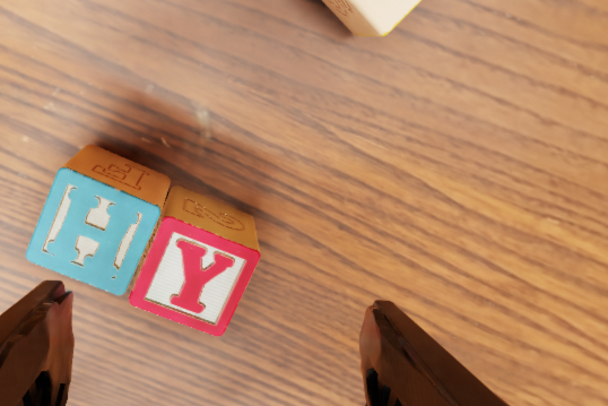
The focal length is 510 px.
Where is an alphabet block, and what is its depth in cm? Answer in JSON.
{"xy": [205, 235], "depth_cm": 14.4}
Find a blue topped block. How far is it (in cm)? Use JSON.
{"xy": [114, 203], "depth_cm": 14.0}
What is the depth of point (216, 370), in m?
0.190
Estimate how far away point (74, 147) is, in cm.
16.8
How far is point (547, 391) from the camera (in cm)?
19.6
